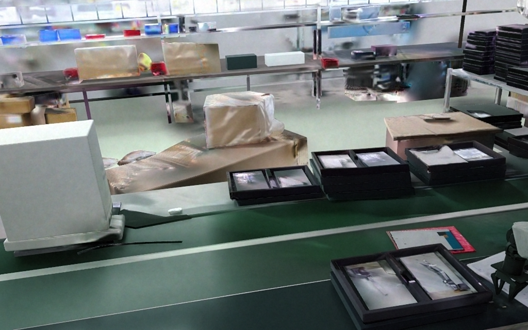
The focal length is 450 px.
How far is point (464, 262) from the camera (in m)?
1.669
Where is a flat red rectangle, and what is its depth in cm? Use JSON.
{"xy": [466, 243], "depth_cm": 179.0}
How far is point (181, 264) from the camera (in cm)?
174.9
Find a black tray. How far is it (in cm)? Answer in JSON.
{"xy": [376, 314], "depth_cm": 133.5}
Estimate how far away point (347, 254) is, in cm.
176.3
